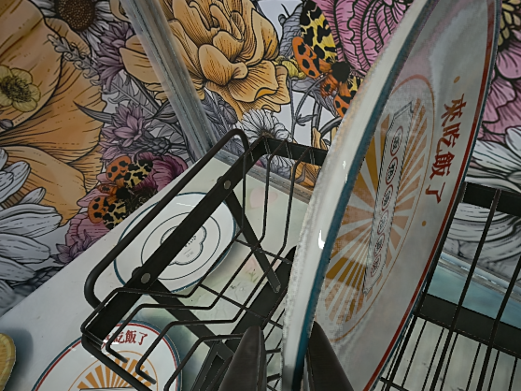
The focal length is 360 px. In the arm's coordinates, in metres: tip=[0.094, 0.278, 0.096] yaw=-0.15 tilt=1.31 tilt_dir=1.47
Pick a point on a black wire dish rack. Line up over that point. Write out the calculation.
Black wire dish rack: pixel (275, 284)
Spot straight below the gripper: (299, 375)
Gap right in the image ≈ -0.058 m
Gap up in the image ≈ 0.181 m
Image right, in the arm's axes = (cos(yaw), sin(yaw)) = (cos(-0.15), sin(-0.15)) = (0.989, -0.149)
Image up, in the arm's axes = (-sin(yaw), cos(yaw)) = (0.149, 0.989)
Move = gap right × image right + gap up × image up = -0.058 × (0.989, -0.149) + 0.181 × (0.149, 0.989) = (-0.030, 0.188) m
Goal = tip + move = (0.094, 0.278) + (-0.030, 0.188) = (0.064, 0.466) m
Distance to move = √((-0.030)² + 0.188²) = 0.190 m
Lined up before moving (within 0.02 m)? 0.190 ≥ 0.02, so no
